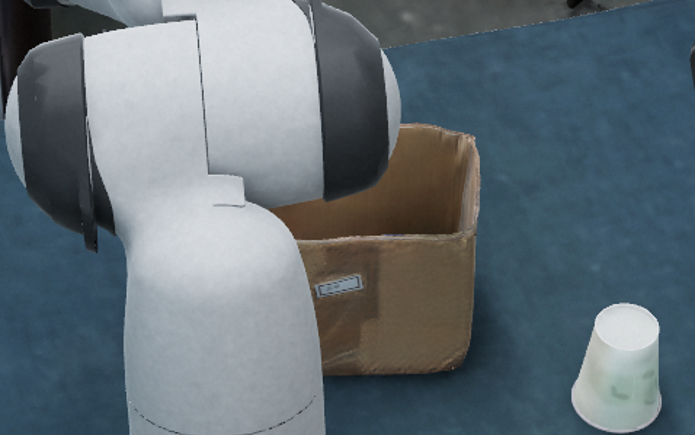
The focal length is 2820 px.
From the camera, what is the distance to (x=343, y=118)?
1.539 metres

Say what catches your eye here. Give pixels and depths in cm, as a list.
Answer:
- white cup [617,364]: 223.8 cm

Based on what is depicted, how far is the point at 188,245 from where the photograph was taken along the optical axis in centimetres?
150.6

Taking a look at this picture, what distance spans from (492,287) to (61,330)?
14.38 inches

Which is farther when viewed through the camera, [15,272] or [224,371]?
[15,272]

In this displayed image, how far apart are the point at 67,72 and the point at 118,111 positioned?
3.7 centimetres

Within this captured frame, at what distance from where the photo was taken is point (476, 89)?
2.572m

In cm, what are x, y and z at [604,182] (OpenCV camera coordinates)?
(22.7, -3.1, 248.9)

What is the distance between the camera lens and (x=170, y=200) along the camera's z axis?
153.4cm

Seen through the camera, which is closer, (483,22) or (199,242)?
(199,242)

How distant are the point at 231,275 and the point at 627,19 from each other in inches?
47.86

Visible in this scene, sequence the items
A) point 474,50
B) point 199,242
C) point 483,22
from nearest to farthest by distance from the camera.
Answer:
point 199,242 → point 474,50 → point 483,22

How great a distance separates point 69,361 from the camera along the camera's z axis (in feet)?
7.596

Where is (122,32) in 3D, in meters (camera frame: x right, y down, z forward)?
(-0.125, -0.102, 1.564)

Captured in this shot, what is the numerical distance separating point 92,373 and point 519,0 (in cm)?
164.2

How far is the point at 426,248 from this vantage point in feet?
7.248

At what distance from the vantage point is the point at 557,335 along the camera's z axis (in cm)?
235.5

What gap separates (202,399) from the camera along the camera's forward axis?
152.1 cm
